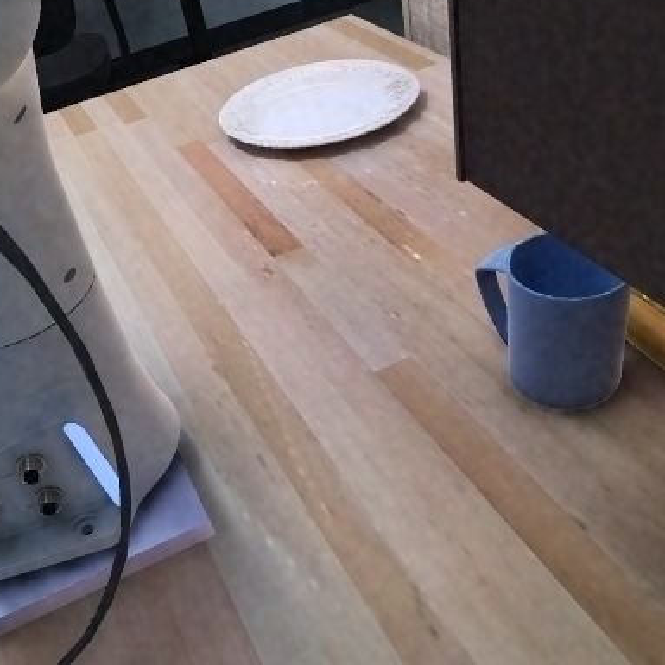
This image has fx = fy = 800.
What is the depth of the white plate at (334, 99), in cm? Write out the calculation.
Real span: about 25.5 cm
Edge pixels: (219, 123), (419, 83)
Span in the image = sqrt((419 - 219)^2 + (123 - 83)^2) = 204 px
Depth = focal length * real span / span in the image = 800 * 25.5 / 204 = 100.0 cm
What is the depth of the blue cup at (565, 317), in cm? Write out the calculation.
Real span: about 12.3 cm
Edge pixels: (536, 234), (595, 403)
Span in the image = sqrt((595 - 536)^2 + (403 - 234)^2) = 179 px
Depth = focal length * real span / span in the image = 800 * 12.3 / 179 = 55.0 cm
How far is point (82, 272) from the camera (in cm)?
46.4
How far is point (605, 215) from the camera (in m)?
0.26
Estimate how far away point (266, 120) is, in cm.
102.1
